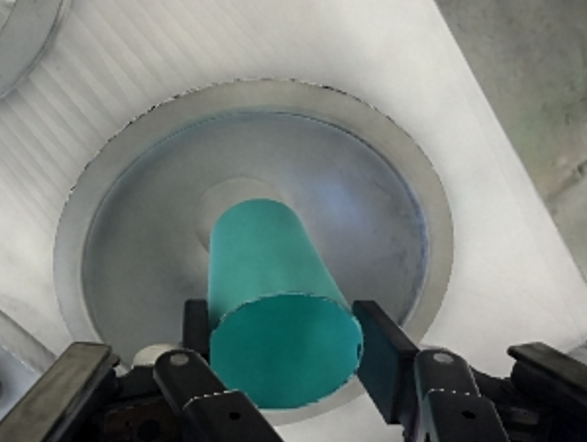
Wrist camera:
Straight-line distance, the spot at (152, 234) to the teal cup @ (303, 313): 9.6 centimetres.
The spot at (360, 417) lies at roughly 26.4 centimetres from the camera.
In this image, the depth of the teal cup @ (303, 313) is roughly 19.9 centimetres.
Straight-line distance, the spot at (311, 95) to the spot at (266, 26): 2.8 centimetres.
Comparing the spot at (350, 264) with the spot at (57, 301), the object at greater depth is the spot at (350, 264).
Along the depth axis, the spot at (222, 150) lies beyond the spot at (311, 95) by 5.6 centimetres.
